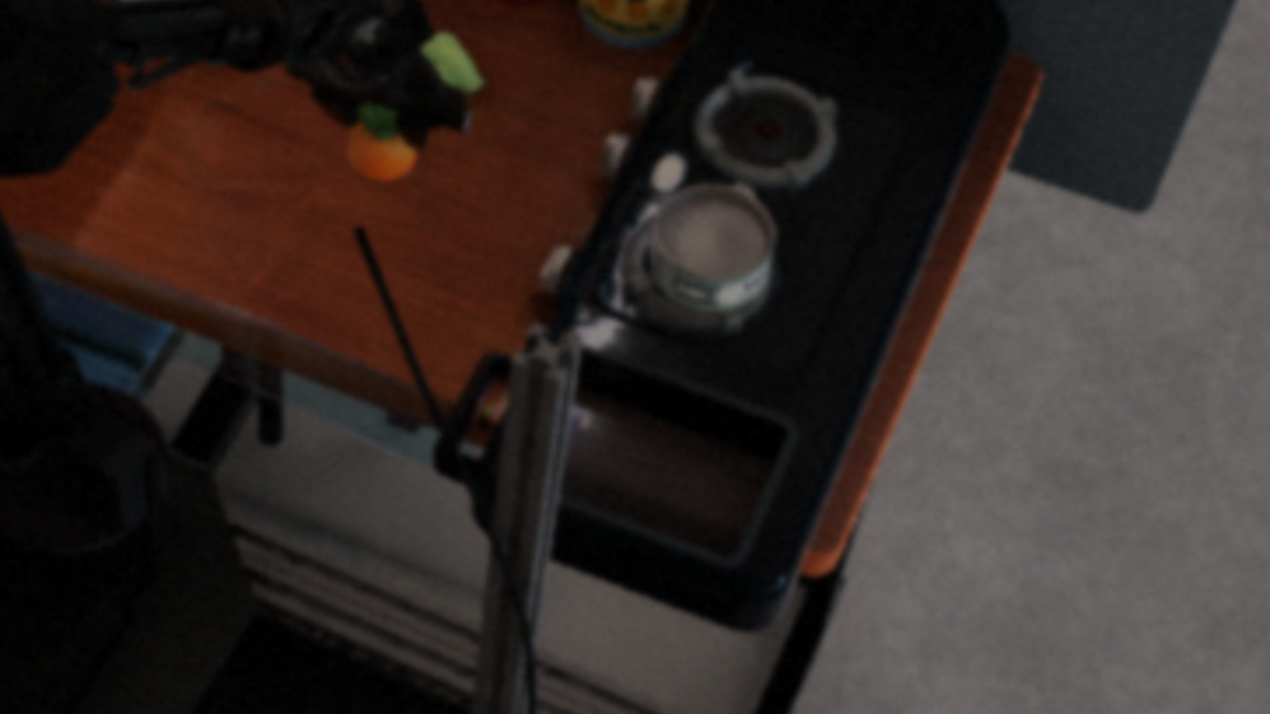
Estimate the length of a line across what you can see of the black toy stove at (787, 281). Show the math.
Real size ≈ 17.9 cm
Edges: (602, 206), (898, 327)
Size in pixels = sqrt((898 - 602)^2 + (327 - 206)^2) = 320 px
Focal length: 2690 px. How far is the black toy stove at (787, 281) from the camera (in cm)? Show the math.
Depth = focal length * real size / size in pixels = 2690 * 17.9 / 320 = 150.5 cm
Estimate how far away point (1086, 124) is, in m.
1.701
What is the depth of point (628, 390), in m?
1.474
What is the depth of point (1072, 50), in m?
1.658
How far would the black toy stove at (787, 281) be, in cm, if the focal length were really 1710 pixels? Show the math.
Depth = focal length * real size / size in pixels = 1710 * 17.9 / 320 = 95.7 cm
